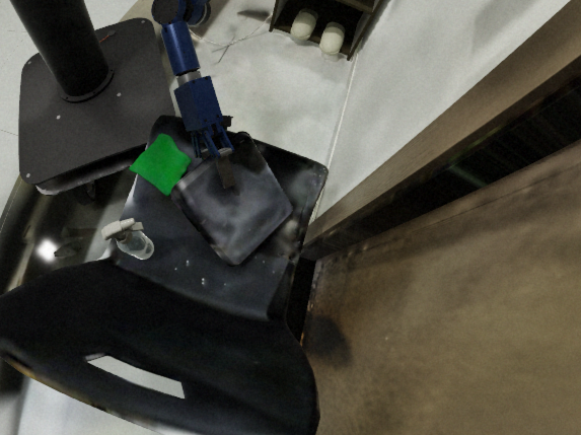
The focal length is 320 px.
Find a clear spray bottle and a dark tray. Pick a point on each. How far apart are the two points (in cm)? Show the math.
Clear spray bottle: pixel (143, 247), depth ≈ 55.9 cm
Dark tray: pixel (229, 214), depth ≈ 59.7 cm
Gap in the image plane ≈ 17.1 cm
Depth gap = 59.7 - 55.9 = 3.8 cm
Straight-line distance = sqrt(gap in the image plane^2 + depth gap^2) = sqrt(17.1^2 + 3.8^2) = 17.5 cm
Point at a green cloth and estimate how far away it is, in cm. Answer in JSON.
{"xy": [164, 167], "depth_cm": 65.9}
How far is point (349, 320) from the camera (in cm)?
73.4
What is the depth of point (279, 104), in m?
1.283
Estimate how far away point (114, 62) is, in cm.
79.4
